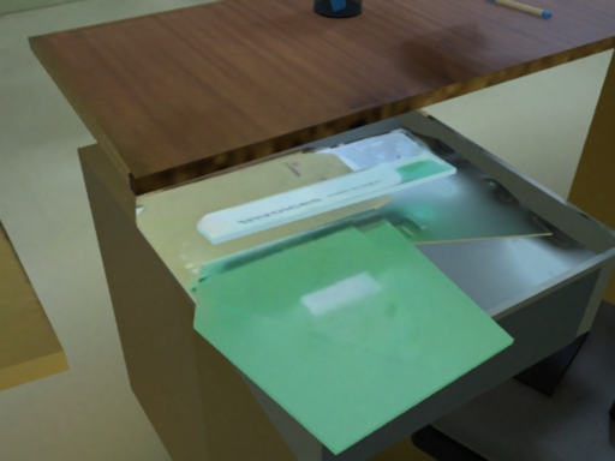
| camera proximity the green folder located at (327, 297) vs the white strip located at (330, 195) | The green folder. |
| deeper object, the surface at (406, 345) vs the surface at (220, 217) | The surface at (220, 217). |
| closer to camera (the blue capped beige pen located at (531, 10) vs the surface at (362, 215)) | The surface at (362, 215). |
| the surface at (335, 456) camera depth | 57 cm. |
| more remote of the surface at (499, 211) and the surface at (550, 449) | The surface at (550, 449). |
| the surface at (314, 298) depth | 59 cm. |
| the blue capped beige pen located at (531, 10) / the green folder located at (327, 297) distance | 76 cm. |
